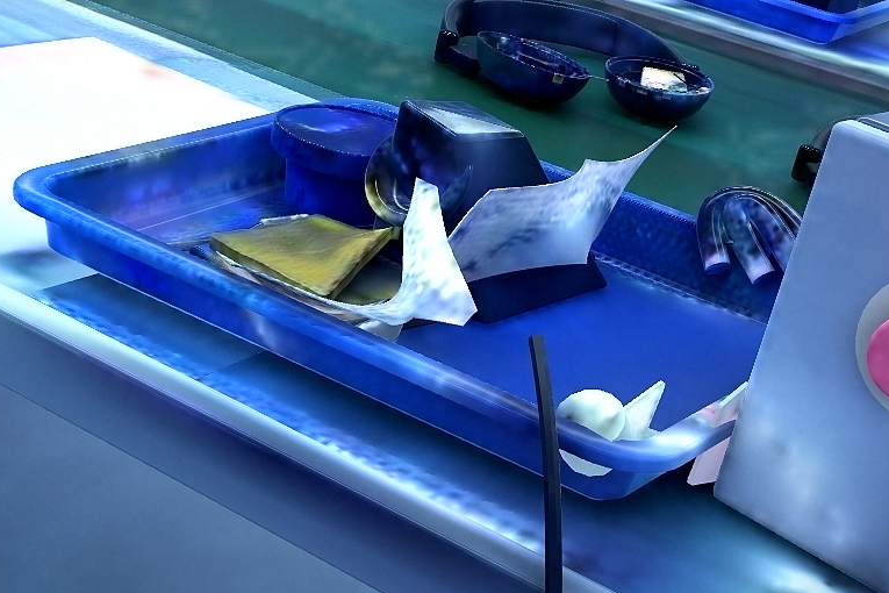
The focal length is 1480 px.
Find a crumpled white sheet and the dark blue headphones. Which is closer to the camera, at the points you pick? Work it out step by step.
Crumpled white sheet: pixel (431, 286), depth ≈ 47.3 cm
Dark blue headphones: pixel (659, 88), depth ≈ 88.2 cm
Depths: 47.3 < 88.2
Closer to the camera: crumpled white sheet
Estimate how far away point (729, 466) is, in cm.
46.6
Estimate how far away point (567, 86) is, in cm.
85.2
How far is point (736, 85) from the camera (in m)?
1.012
